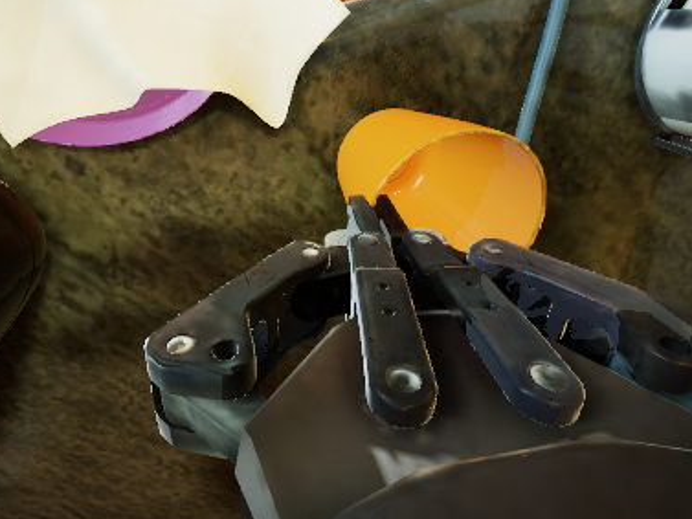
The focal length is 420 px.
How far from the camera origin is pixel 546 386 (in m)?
0.08

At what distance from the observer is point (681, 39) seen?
23.6 centimetres

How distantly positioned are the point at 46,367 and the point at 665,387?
33.8 cm

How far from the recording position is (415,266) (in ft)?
0.41

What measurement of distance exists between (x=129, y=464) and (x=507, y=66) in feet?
1.34

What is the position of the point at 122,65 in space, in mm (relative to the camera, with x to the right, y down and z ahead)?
(-104, -90, 171)

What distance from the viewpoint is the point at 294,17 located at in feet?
0.60

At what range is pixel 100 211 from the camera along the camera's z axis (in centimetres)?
23.4

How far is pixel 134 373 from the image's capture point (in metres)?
0.30

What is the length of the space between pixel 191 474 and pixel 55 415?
0.414 ft

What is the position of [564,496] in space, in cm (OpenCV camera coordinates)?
(1.9, 2.0, 4.4)

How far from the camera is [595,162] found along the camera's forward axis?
0.30m

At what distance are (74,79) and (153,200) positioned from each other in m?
0.08

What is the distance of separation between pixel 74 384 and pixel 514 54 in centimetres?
36.7

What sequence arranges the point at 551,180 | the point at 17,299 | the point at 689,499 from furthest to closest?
the point at 551,180 → the point at 17,299 → the point at 689,499

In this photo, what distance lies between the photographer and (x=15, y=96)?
17.6 centimetres

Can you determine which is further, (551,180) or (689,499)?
(551,180)

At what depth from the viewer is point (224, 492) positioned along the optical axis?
15.42 inches

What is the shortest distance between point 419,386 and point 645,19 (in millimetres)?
282

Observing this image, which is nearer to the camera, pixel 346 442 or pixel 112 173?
pixel 346 442

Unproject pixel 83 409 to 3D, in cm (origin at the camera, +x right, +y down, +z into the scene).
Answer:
(-20.5, 11.4, 30.9)

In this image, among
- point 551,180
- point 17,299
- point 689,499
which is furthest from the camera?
point 551,180
